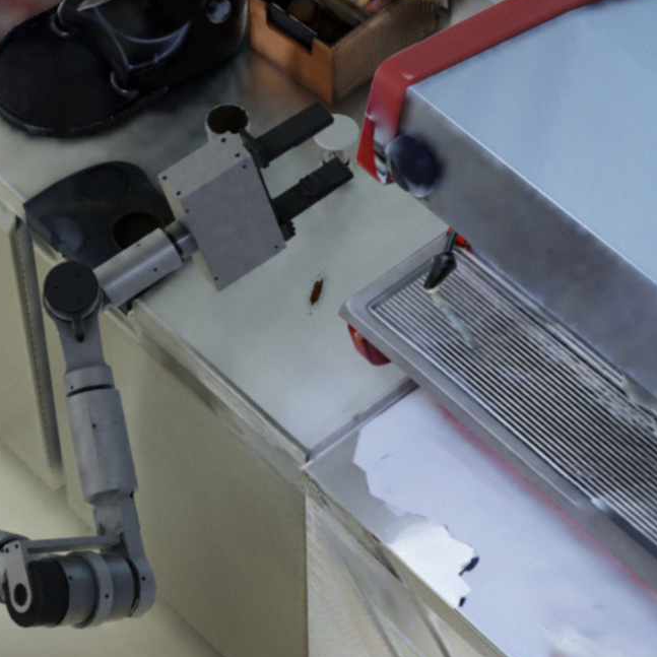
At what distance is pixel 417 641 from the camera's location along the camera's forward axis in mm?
3269

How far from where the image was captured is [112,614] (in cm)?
251.5

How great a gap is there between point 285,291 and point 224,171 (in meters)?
0.80

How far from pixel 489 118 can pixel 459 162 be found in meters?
0.06

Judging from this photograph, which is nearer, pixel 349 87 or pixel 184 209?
pixel 184 209

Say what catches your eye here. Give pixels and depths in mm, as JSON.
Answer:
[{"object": "espresso machine", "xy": [623, 161], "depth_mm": 2872}, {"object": "black coffee grinder", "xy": [138, 28], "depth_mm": 3598}]

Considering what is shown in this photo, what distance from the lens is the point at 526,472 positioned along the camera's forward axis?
3056mm

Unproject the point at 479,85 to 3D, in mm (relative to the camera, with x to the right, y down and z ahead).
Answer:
(160, -257, 2929)

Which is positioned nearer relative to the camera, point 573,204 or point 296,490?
point 573,204

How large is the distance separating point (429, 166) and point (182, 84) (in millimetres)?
774

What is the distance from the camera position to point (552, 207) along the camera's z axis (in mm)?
2809

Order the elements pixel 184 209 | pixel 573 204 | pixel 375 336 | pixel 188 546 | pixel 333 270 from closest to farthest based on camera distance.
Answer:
pixel 184 209, pixel 573 204, pixel 375 336, pixel 333 270, pixel 188 546

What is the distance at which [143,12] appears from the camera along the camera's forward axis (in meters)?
3.59

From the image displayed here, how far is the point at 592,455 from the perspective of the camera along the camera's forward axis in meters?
3.06

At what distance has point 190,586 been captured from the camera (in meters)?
3.83

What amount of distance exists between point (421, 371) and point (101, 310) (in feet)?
1.91

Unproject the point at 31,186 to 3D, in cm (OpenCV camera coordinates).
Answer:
(-37.9, -18.2, 351.9)

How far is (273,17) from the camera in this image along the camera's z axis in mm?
3598
